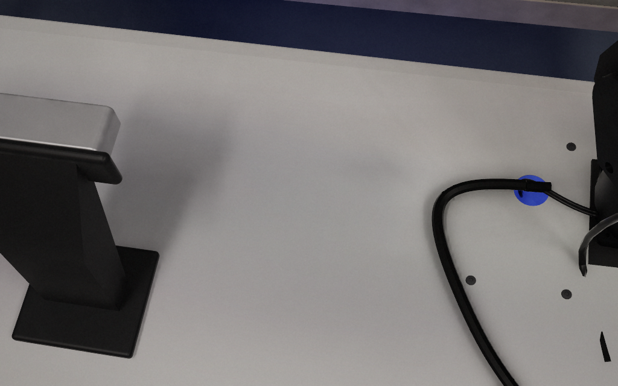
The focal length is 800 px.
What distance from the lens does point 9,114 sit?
35.2cm

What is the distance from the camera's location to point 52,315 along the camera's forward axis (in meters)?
0.423

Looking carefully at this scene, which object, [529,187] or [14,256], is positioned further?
[529,187]

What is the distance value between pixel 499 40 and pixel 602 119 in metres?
1.062

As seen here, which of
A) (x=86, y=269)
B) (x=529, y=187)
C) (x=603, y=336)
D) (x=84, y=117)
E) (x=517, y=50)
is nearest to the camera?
(x=84, y=117)

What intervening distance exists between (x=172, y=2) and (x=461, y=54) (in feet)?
1.738

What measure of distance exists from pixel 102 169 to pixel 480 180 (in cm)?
20.8

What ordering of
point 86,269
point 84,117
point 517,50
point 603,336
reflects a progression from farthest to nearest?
point 517,50 → point 603,336 → point 86,269 → point 84,117

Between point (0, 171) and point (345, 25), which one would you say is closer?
point (0, 171)

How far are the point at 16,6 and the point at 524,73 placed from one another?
92.3 cm

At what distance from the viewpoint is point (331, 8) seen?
1.431 meters

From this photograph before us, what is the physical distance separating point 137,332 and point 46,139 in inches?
4.86

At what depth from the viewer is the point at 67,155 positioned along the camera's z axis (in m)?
0.340

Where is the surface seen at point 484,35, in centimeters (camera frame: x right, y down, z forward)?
(30.5, -27.4, 138.9)

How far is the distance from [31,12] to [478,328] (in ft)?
4.194

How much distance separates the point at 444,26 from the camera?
140.1 cm

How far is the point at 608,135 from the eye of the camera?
14.42 inches

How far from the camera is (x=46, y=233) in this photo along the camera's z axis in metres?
0.362

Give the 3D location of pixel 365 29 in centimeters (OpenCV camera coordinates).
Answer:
(10.0, -28.9, 140.9)

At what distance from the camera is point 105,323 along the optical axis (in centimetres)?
42.0

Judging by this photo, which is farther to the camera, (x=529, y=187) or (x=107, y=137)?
(x=529, y=187)

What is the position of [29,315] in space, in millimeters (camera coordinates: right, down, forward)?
(-148, 65, 424)

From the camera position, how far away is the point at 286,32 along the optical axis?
141.6 centimetres
